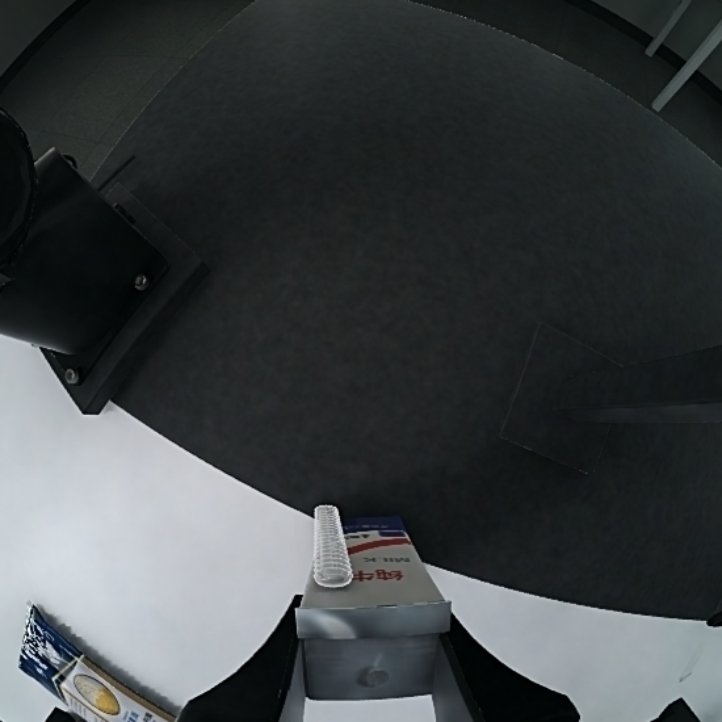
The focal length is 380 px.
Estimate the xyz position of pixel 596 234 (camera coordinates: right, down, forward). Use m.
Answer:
(0.162, -0.085, 0.212)

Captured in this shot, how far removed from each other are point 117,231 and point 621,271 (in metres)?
0.30

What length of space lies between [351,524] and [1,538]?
0.29 m

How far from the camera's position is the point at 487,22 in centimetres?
111.8

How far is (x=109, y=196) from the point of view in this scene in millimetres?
198

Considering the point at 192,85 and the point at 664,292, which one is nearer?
the point at 664,292

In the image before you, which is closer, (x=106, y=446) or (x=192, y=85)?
(x=106, y=446)

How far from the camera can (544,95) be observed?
22.8cm

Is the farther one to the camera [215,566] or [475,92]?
[475,92]

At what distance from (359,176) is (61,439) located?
26.3 cm

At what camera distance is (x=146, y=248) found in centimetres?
17.4

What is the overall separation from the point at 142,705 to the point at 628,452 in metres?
0.38

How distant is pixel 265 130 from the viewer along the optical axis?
0.22m

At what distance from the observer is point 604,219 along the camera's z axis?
0.701ft

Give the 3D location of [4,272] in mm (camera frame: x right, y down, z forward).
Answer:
(-133, -31, 92)

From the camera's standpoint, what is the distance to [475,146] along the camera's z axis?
21.9 cm

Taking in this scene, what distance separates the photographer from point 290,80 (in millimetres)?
227

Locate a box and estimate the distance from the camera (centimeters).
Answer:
(343,638), 8.7 centimeters
